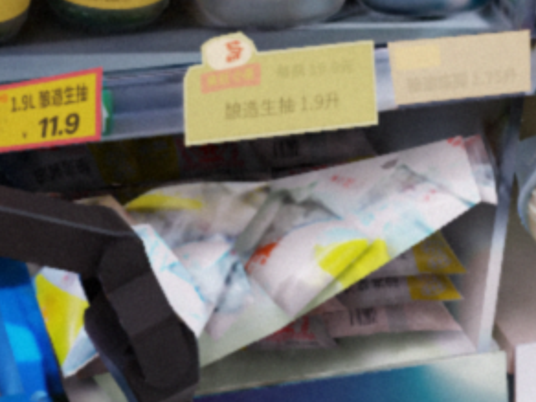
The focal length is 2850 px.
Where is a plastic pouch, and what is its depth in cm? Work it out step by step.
Position in the image: (298, 276)
Endpoints: (261, 288), (337, 216)
Span in pixels = √((337 - 261)² + (288 - 216)²) = 105 px
Actual span ≈ 8.5 cm
Distance = focal length · actual span / span in pixels = 2850 · 8.5 / 105 = 230.7 cm
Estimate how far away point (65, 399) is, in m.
2.17
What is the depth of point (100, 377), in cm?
231.3
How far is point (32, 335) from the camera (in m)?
2.20
